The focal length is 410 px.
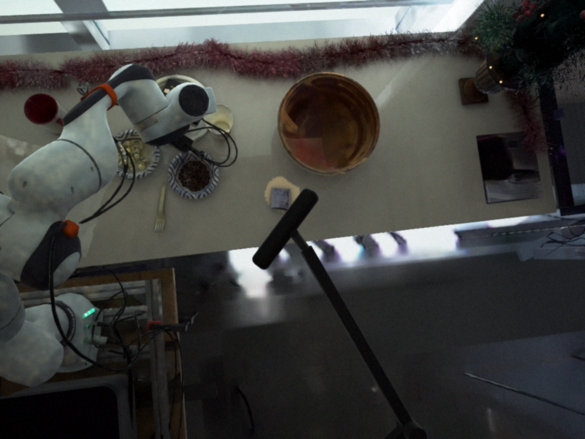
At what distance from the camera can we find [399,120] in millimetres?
1339

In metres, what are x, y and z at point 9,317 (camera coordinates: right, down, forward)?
(-0.489, 0.169, 0.700)

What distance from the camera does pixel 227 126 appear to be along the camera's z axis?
1.265 metres

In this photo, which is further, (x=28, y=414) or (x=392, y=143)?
(x=392, y=143)

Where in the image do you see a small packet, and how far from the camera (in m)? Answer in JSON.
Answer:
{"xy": [284, 199], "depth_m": 1.255}

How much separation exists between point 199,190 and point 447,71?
0.918 m

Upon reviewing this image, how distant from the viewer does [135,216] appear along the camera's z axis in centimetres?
121.6

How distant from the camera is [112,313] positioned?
1.211 metres

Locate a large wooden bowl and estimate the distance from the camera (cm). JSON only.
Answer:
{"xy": [331, 140], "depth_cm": 129.5}

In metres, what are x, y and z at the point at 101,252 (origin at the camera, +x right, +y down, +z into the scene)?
(-0.564, 0.099, 1.196)

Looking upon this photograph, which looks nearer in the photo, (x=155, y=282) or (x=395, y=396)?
(x=395, y=396)

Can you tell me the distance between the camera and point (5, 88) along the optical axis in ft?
3.897

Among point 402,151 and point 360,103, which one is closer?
point 360,103

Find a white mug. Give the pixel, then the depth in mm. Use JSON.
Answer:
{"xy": [40, 104], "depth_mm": 1152}

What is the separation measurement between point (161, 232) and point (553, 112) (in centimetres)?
133.6

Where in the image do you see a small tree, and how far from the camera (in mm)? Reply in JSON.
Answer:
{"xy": [534, 52], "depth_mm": 1008}

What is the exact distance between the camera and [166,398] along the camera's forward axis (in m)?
1.217

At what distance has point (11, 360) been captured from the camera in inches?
31.76

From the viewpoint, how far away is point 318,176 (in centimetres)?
129.1

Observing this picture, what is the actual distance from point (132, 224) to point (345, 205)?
0.655 meters

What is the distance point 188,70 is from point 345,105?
1.666ft
